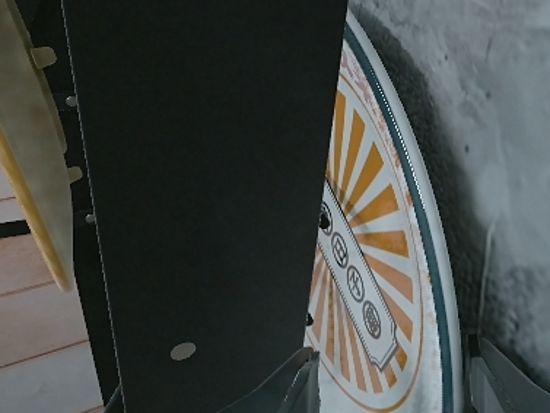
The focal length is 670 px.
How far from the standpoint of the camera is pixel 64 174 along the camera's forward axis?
0.743ft

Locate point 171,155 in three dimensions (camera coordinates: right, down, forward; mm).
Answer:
(-20, -10, 136)

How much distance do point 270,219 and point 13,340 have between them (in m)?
0.511

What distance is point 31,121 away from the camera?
0.195 m

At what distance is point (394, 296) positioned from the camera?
0.178 m

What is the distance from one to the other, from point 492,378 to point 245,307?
0.244 feet

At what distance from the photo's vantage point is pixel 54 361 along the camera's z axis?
597mm

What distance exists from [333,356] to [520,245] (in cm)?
11.2

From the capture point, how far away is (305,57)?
0.132 metres

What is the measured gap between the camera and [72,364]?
1.953 feet

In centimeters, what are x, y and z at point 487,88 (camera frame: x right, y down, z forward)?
(4.4, -2.5, 13.3)

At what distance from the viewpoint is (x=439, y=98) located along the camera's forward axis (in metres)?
0.151

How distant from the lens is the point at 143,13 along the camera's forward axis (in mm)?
116

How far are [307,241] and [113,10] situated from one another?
0.076m

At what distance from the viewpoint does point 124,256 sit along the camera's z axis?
5.88 inches

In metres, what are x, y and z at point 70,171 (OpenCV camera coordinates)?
(-0.077, -0.014, 0.275)
